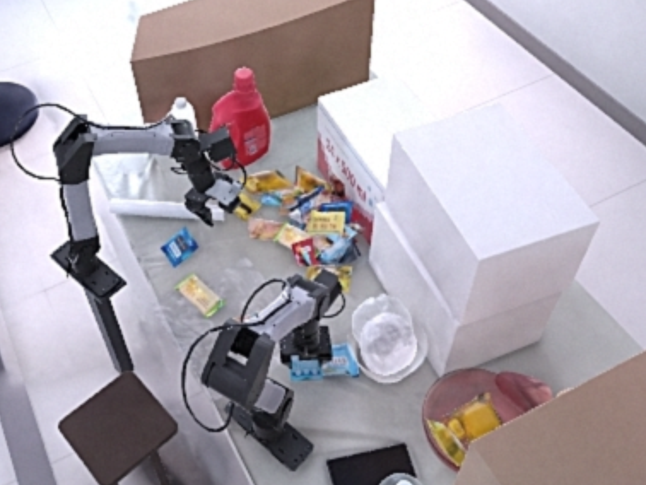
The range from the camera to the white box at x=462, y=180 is 1.5 meters.
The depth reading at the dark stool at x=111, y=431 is 1.8 meters.
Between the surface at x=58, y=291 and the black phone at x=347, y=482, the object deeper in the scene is the surface at x=58, y=291.
